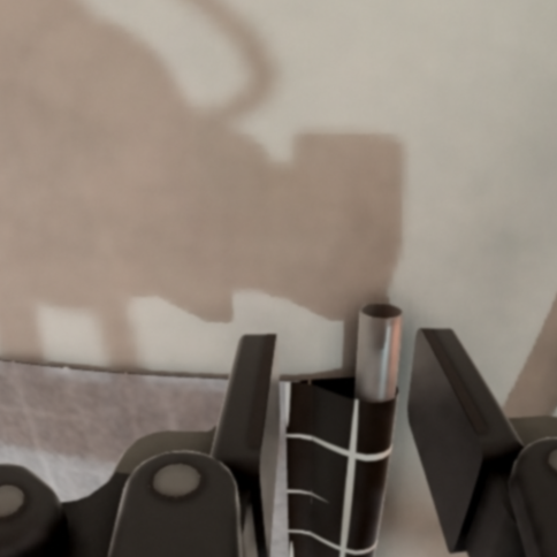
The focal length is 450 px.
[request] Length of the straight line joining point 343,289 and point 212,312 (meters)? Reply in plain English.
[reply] The distance is about 0.04 metres.
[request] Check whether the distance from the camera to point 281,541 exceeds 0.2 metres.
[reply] No
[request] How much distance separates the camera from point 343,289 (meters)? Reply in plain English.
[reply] I'd say 0.12 metres.
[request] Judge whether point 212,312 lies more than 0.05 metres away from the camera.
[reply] Yes
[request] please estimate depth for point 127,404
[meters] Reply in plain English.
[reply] The camera is 0.13 metres from point 127,404.
